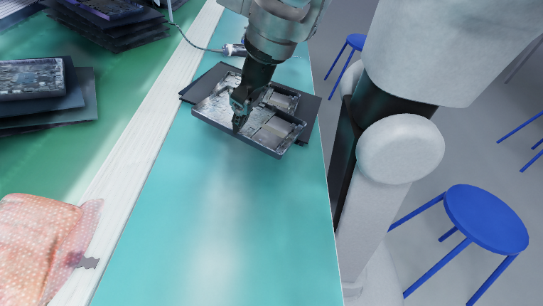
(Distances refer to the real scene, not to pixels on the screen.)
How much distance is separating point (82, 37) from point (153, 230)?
0.760 meters

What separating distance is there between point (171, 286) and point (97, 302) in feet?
0.303

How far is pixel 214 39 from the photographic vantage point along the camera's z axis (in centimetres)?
100.2

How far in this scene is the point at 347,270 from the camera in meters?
0.843

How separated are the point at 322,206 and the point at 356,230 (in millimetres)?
185

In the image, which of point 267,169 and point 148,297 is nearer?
point 148,297

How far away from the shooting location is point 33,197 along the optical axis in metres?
0.443

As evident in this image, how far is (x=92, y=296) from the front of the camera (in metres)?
0.383

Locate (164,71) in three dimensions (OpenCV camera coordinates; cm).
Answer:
(-29.3, -22.3, 79.0)

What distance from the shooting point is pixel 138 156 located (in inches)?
22.04

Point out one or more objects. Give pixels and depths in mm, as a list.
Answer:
- dark rectangular sheet (61, 104): 599 mm
- circuit board (29, 85): 606 mm
- rail (119, 178): 516 mm
- small dark strip (87, 265): 401 mm
- foam mat (147, 13): 950 mm

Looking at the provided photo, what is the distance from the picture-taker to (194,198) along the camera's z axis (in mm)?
523

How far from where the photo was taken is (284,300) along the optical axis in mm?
425

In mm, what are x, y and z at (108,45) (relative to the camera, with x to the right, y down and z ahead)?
(-497, -326, 878)

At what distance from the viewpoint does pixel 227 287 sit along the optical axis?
42.4 cm

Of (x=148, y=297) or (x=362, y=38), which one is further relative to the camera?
(x=362, y=38)

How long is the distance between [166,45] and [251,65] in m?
0.654

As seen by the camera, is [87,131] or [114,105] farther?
[114,105]
